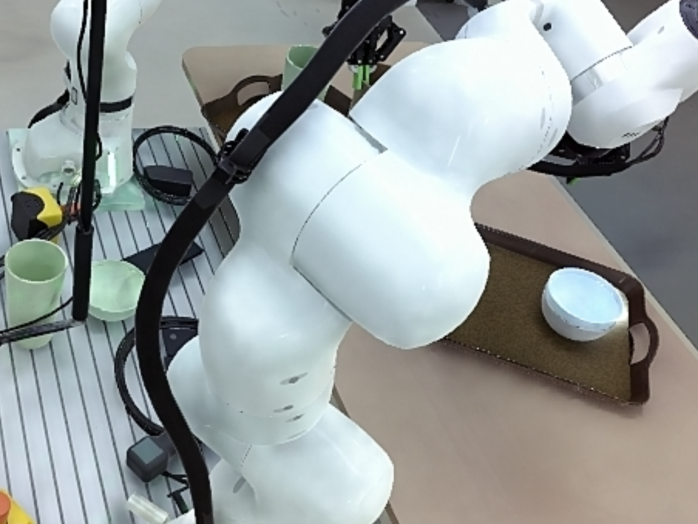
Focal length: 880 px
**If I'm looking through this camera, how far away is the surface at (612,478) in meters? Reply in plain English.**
Its depth is about 1.24 m.

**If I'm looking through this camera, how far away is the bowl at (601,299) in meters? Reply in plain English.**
Its depth is about 1.42 m.

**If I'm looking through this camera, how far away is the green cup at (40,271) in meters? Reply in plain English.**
Its depth is about 1.29 m.

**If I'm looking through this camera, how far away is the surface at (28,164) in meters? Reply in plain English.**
Its depth is about 1.52 m.

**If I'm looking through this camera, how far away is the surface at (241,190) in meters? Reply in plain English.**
Its depth is about 0.64 m.

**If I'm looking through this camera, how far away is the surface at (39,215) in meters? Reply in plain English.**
Its depth is about 1.40 m.

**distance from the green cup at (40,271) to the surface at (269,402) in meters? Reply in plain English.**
Estimated: 0.73 m.

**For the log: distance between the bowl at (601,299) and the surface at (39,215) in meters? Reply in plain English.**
Just about 0.90 m.

